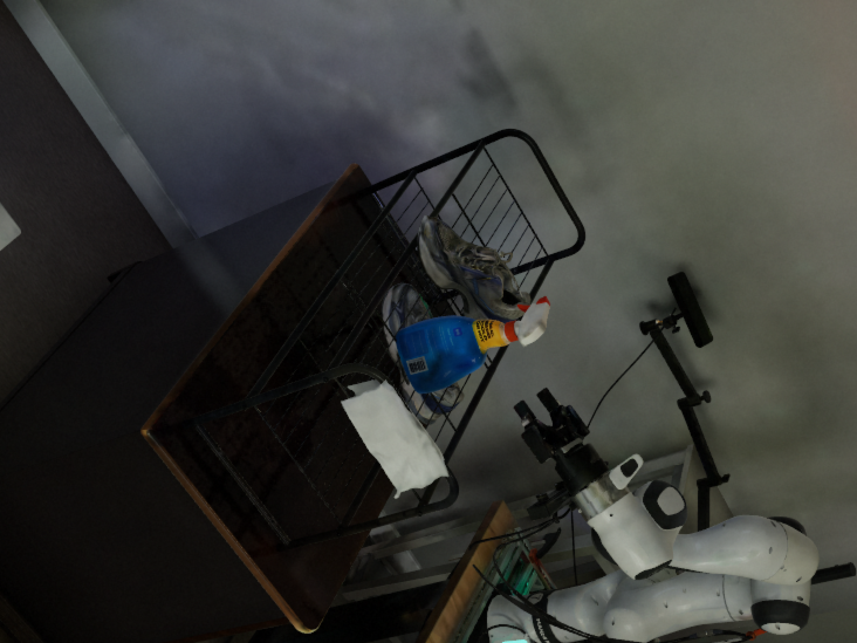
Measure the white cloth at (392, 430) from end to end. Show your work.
Physical span ≈ 19.1 cm
Endpoints: (365, 382), (424, 487)
Apparent span = √((424 − 365)² + (487 − 382)²) = 120 px
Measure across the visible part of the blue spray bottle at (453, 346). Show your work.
Physical span ≈ 10.7 cm
Endpoints: (442, 316), (465, 375)
Apparent span = √((465 − 442)² + (375 − 316)²) = 63 px
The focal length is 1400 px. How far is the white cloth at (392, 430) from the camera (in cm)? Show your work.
Depth = focal length × physical span / apparent span = 1400 × 19.1 / 120 = 222.8 cm
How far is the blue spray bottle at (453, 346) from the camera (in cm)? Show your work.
Depth = focal length × physical span / apparent span = 1400 × 10.7 / 63 = 237.8 cm
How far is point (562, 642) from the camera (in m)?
2.888
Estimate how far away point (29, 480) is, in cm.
250.7
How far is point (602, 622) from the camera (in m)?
2.844
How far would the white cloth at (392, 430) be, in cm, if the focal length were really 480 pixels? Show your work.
Depth = focal length × physical span / apparent span = 480 × 19.1 / 120 = 76.4 cm
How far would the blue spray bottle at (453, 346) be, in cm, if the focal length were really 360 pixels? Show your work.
Depth = focal length × physical span / apparent span = 360 × 10.7 / 63 = 61.1 cm
